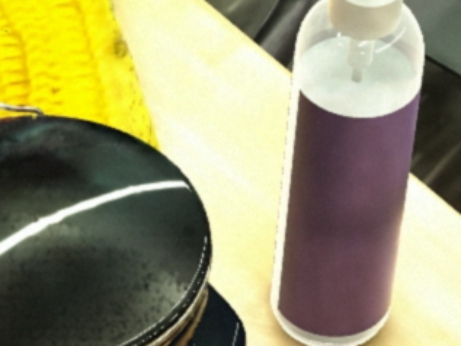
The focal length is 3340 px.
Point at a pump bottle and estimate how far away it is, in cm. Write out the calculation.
Location: (335, 297)
Edges: (282, 165), (408, 182)
Span in pixels = sqrt((408 - 282)^2 + (182 - 165)^2) = 127 px
Physical span: about 4.6 cm
Depth = focal length * physical span / span in pixels = 3340 * 4.6 / 127 = 121.0 cm
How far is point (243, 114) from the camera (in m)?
1.346
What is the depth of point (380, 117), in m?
1.172
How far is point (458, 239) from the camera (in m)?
1.311
